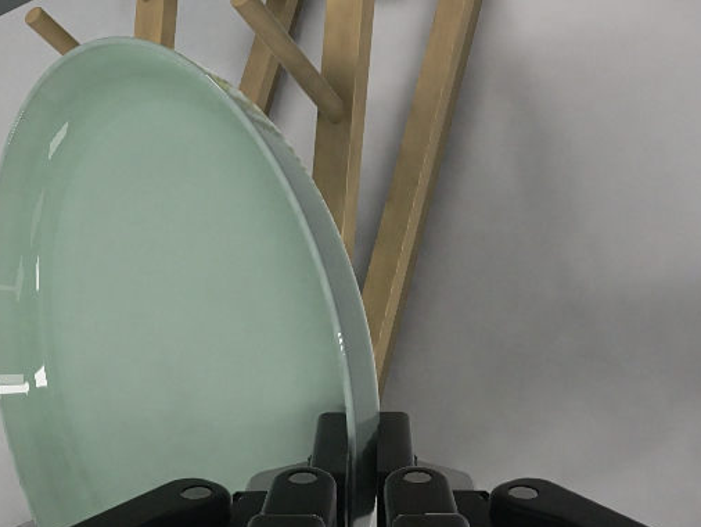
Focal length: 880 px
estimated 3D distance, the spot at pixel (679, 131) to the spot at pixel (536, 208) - 6.8 cm
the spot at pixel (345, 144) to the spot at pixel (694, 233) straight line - 14.6 cm
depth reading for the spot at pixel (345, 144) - 35.9 cm
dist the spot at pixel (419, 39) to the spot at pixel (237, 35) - 13.2 cm
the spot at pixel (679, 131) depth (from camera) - 36.9 cm
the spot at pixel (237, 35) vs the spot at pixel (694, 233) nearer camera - the spot at pixel (694, 233)
